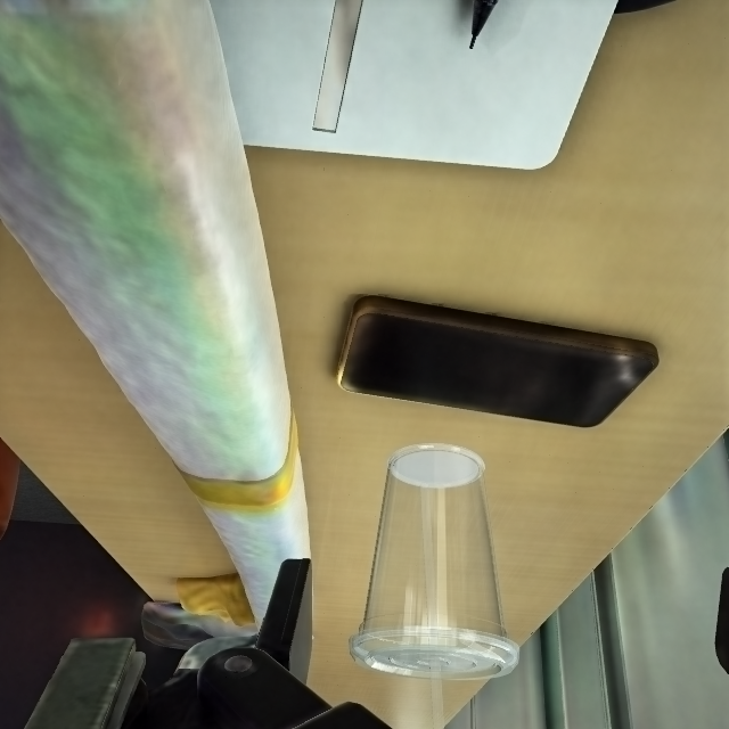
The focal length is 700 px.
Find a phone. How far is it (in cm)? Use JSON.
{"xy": [573, 365], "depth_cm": 34.0}
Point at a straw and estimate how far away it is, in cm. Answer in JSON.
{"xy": [434, 685], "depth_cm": 38.5}
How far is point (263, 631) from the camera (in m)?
0.120
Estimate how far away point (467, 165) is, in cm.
25.4
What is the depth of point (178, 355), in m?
0.224
